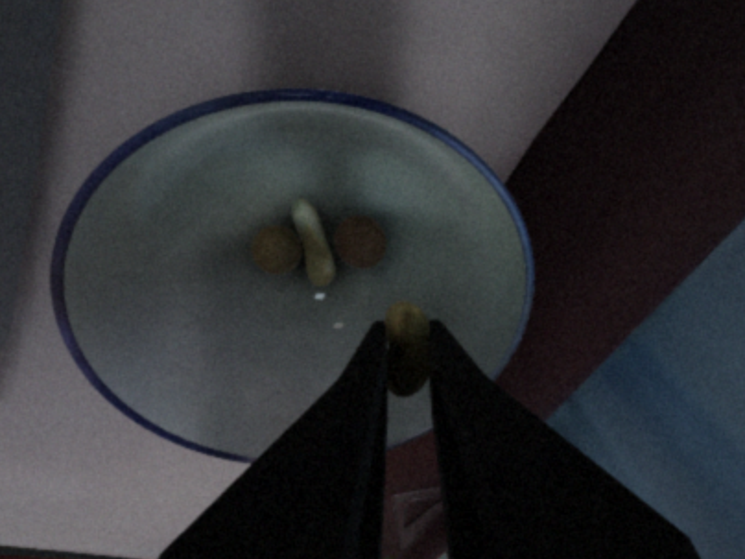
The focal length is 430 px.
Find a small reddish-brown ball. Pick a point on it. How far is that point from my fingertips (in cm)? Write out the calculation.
Where the fingertips would meet: pixel (407, 337), depth ~ 11.8 cm
Small reddish-brown ball: pixel (358, 233), depth ~ 16.8 cm
Forward = object depth - fingertip depth = 16.8 - 11.8 = 5.0 cm
Right of the fingertips ~ -1.9 cm
Down from the fingertips ~ -3.2 cm
Total distance = sqrt(forward**2 + right**2 + down**2) = sqrt(5.0**2 + (-1.9)**2 + (-3.2)**2) = 6.2 cm
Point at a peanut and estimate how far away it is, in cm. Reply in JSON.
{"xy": [401, 373], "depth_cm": 11.3}
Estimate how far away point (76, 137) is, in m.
0.15
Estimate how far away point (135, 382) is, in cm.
13.7
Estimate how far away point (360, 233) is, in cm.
16.8
